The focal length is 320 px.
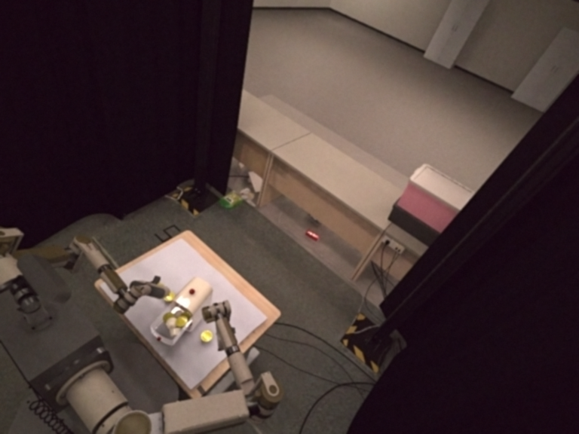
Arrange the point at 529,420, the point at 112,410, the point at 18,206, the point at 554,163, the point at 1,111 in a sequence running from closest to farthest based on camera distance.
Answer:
1. the point at 112,410
2. the point at 529,420
3. the point at 554,163
4. the point at 1,111
5. the point at 18,206

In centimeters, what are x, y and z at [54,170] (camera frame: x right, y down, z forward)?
(-160.8, -31.7, 216.5)

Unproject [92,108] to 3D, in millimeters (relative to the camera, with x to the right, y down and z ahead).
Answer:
(-1254, -688, 2011)

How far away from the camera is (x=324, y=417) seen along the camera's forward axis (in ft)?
6.614

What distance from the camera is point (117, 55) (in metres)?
1.865

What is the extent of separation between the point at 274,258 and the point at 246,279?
33.9cm

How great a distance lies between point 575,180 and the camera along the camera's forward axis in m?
1.386

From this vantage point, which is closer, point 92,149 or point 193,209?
point 92,149

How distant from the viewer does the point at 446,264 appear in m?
1.768

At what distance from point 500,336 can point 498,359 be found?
0.074m

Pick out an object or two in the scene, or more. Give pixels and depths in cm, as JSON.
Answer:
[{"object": "cream container", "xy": [194, 297], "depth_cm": 145.3}]

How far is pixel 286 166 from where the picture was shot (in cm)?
278.9

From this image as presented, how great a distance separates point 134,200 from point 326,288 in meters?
1.778

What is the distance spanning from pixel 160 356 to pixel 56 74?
1699 millimetres

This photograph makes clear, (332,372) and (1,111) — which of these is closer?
(1,111)

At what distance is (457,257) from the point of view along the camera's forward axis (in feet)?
5.579

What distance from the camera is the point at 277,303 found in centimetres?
250.8

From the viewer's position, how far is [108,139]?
2113mm
